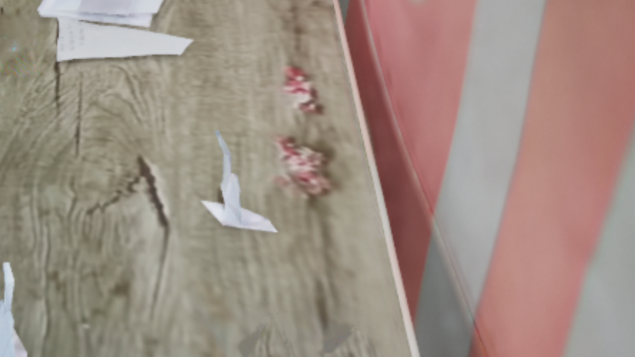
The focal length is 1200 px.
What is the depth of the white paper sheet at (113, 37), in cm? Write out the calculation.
True size: about 9.7 cm
Edges: (59, 37), (183, 37)
Size in the image = 183 - 59 = 124 px
Depth = focal length * true size / size in the image = 1200 * 9.7 / 124 = 93.9 cm
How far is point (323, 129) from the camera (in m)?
0.872
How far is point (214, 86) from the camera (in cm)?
90.8
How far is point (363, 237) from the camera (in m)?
0.778
